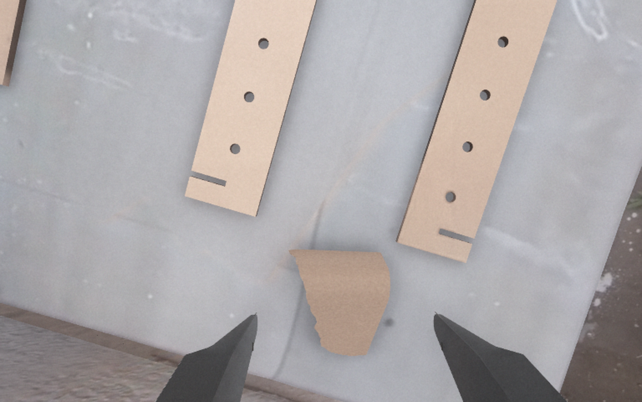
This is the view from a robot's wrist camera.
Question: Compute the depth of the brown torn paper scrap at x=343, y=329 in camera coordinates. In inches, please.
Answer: 5.6 inches.

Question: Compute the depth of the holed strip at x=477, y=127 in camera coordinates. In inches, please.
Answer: 5.7 inches.

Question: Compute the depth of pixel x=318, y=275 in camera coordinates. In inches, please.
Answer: 5.1 inches.

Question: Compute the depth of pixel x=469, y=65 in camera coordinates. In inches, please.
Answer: 5.6 inches.

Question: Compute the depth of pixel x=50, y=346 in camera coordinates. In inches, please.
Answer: 19.3 inches.

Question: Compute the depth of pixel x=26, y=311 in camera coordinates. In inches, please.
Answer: 21.3 inches.

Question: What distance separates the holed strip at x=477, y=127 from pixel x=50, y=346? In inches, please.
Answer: 25.7 inches.

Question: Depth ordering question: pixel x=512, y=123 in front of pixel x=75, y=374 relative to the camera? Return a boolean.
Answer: True

